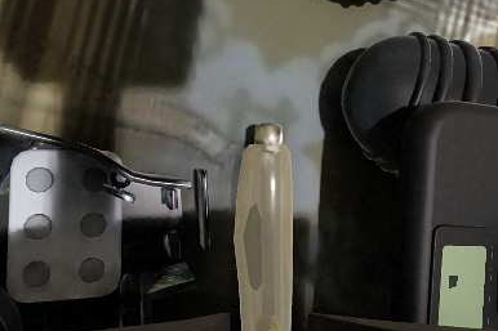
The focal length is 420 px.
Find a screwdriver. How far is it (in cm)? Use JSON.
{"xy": [262, 165], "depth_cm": 10.2}
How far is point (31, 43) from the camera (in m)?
0.100
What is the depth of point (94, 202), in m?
0.093
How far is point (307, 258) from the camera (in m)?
0.118
